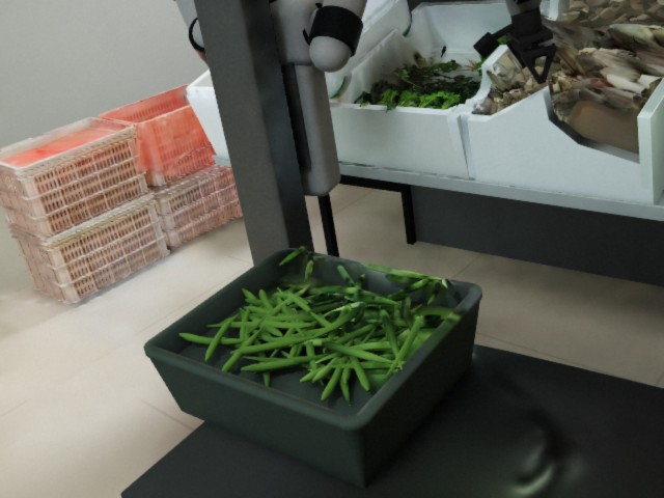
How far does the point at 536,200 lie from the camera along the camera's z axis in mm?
1543

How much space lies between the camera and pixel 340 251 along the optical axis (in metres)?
2.924

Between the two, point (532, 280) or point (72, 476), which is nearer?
point (72, 476)

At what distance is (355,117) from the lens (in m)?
1.741

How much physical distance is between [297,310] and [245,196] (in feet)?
1.271

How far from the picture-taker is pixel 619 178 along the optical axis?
1.393 m

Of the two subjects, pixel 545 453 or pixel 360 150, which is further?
pixel 360 150

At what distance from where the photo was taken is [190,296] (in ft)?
9.114

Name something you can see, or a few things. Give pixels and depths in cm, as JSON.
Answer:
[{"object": "white box", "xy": [500, 153], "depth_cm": 152.8}]

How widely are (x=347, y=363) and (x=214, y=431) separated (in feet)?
0.833

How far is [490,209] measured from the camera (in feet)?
8.593

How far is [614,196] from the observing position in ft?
4.681

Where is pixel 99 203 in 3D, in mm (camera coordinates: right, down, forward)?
(-922, -179, 2842)

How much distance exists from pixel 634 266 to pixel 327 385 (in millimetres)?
1740

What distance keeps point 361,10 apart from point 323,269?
0.519 metres

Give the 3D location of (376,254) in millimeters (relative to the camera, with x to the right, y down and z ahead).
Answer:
(175, 23, 2852)

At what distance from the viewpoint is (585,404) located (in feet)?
3.356

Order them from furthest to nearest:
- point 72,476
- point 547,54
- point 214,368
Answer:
point 72,476 > point 547,54 > point 214,368
